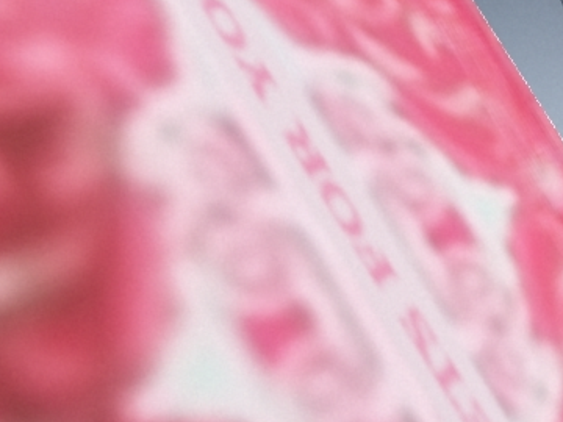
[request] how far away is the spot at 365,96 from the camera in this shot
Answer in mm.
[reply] 168 millimeters
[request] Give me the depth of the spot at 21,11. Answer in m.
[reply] 0.128 meters
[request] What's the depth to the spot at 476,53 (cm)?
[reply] 19.9 centimeters
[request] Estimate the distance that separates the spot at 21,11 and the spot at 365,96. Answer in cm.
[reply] 6.0 centimeters
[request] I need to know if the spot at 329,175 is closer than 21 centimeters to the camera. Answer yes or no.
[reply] yes
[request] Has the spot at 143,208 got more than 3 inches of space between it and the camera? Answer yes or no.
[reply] yes
